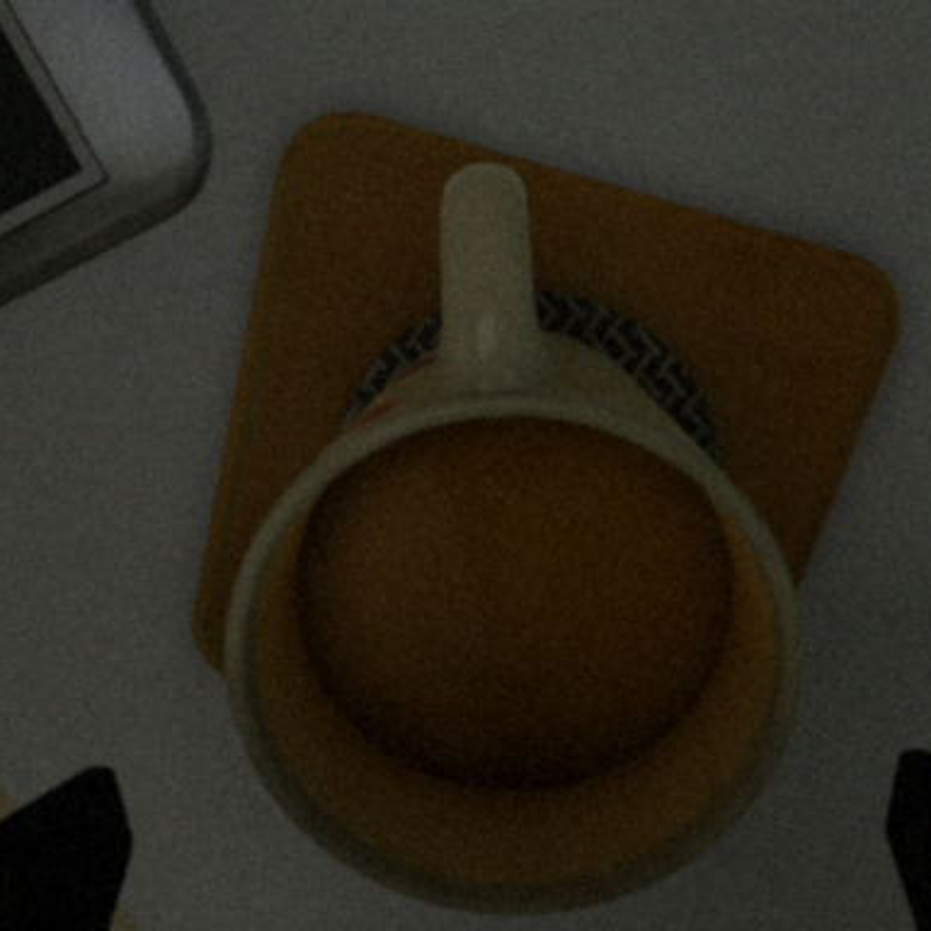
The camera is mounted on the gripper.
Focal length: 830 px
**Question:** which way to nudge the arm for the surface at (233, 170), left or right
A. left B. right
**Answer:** A

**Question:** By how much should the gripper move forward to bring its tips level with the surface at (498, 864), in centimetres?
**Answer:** 1.6 cm

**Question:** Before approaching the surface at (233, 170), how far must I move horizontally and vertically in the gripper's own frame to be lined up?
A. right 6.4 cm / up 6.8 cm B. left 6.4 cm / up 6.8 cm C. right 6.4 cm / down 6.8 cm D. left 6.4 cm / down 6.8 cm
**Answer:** B

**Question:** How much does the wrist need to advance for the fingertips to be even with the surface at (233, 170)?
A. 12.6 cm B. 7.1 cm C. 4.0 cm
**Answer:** A

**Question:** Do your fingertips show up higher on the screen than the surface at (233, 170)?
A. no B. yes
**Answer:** A

